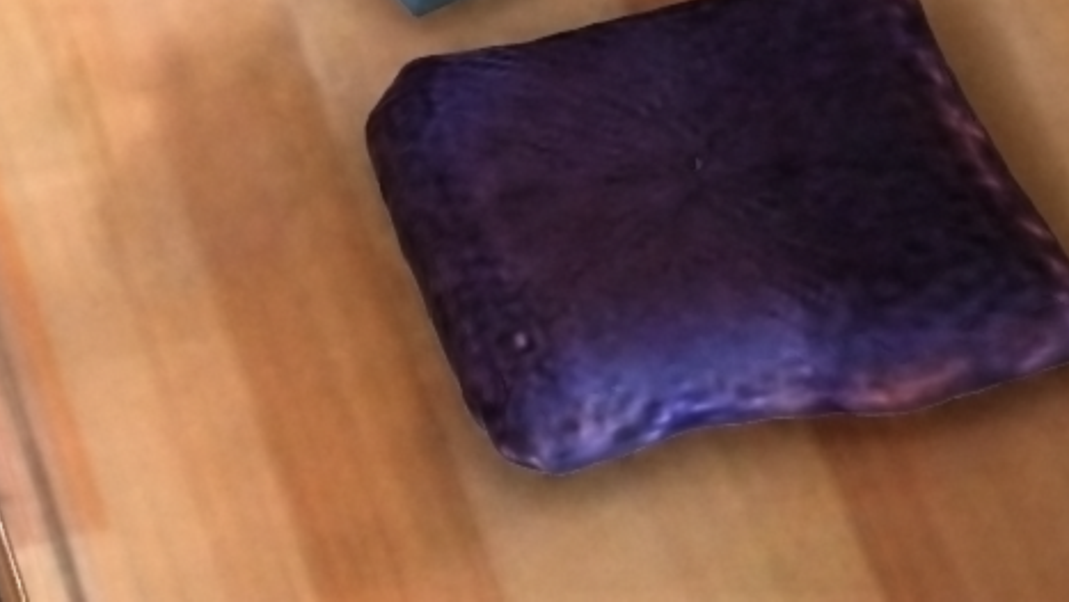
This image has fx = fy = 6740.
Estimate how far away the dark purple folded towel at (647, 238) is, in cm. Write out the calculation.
Actual size: about 10.7 cm
Opposite edges: (421, 300), (995, 145)
Size in pixels = sqrt((995 - 421)^2 + (300 - 145)^2) = 595 px
Depth = focal length * actual size / size in pixels = 6740 * 10.7 / 595 = 121.2 cm
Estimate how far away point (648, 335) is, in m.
1.175
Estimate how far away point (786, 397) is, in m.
1.178
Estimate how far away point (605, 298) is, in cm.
118.1
